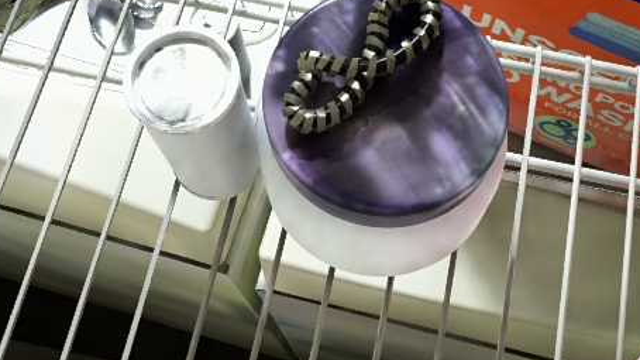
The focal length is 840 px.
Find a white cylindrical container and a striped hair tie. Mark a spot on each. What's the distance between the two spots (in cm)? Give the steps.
White cylindrical container: pixel (213, 148), depth ≈ 31.5 cm
Striped hair tie: pixel (382, 64), depth ≈ 29.8 cm
Gap across the image ≈ 7.1 cm
Depth gap = 31.5 - 29.8 = 1.7 cm
Straight-line distance = sqrt(gap across the image^2 + depth gap^2) = sqrt(7.1^2 + 1.7^2) = 7.3 cm
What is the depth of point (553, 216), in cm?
60.2
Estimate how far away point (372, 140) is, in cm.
29.6
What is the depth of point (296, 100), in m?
0.29
